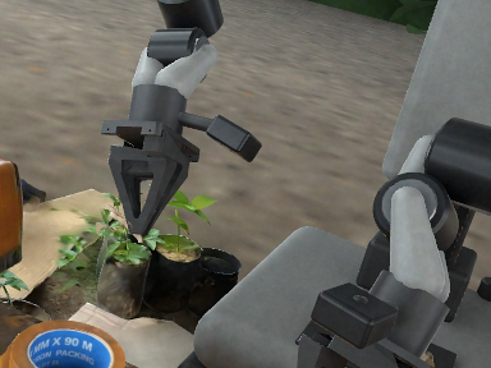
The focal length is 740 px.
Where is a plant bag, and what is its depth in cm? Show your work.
Pixel: (119, 300)
Edge pixels: (99, 275), (144, 284)
Apparent size = sqrt((144 - 99)^2 + (284 - 275)^2) = 46 px
Physical size ≈ 8.0 cm
Distance from the camera = focal length * physical size / apparent size = 740 * 8.0 / 46 = 128.7 cm
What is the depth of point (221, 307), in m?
1.042
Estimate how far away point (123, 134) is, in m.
0.734
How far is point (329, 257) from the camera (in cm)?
126.5
